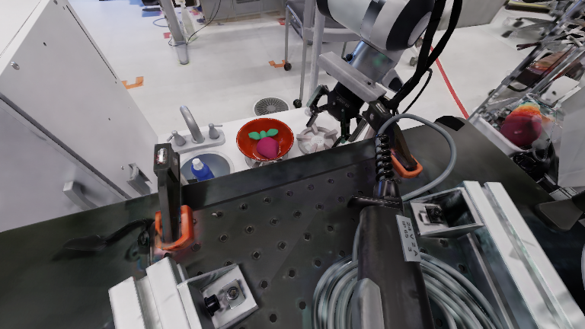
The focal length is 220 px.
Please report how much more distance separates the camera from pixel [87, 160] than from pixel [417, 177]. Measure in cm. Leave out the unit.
8.4
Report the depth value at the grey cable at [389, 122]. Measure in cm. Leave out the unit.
25.3
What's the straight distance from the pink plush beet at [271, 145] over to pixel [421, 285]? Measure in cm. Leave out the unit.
49.0
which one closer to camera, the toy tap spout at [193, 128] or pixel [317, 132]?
toy tap spout at [193, 128]
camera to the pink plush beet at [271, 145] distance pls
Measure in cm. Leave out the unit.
60.0
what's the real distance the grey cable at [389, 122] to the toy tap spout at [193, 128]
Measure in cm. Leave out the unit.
45.1
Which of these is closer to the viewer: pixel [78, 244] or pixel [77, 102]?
pixel [78, 244]
